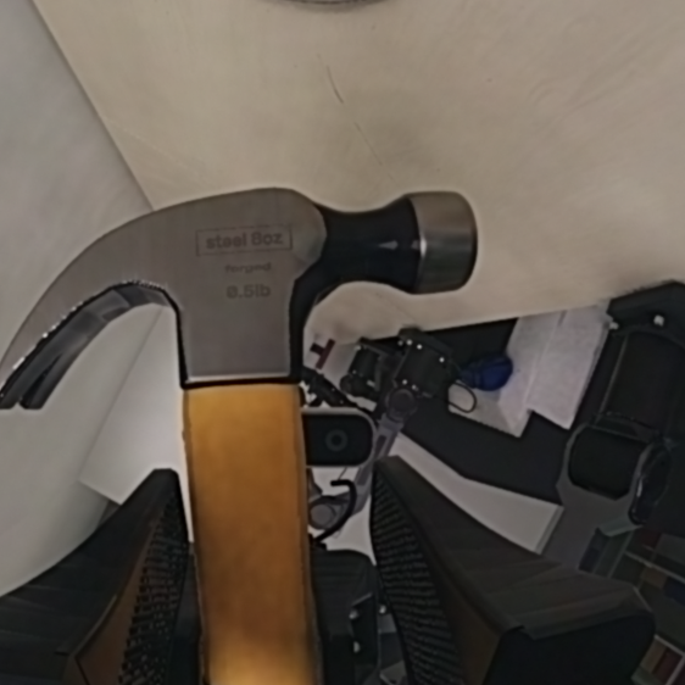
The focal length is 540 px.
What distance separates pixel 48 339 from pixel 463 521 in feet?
0.279

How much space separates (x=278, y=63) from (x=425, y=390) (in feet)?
2.643

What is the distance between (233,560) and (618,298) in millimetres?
511

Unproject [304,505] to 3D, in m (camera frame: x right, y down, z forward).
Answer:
(-0.007, 0.033, 0.106)

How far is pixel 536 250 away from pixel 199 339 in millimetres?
488

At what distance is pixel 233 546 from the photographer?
0.326ft

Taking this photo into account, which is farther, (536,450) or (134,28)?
(536,450)

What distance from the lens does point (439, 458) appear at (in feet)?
4.227

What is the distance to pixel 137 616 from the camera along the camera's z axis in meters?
0.074

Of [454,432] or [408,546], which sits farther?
[454,432]

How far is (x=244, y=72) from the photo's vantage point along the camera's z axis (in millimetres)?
448

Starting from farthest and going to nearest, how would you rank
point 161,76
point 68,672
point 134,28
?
point 161,76 > point 134,28 > point 68,672

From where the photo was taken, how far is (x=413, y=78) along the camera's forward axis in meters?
0.356

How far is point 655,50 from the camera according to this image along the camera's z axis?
22.1 centimetres

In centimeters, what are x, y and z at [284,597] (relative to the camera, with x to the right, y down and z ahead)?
(-1.1, 5.2, 10.1)

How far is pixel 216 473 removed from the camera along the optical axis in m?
0.100

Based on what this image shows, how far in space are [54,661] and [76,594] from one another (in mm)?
20

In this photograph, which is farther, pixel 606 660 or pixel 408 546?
pixel 408 546

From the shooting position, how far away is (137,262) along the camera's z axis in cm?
10.0

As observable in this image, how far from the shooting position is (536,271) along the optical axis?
569mm

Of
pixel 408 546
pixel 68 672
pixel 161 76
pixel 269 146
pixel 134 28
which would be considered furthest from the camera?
pixel 269 146

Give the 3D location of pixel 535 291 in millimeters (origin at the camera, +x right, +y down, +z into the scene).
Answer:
(235, -61, 626)

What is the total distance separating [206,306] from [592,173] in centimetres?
35.0
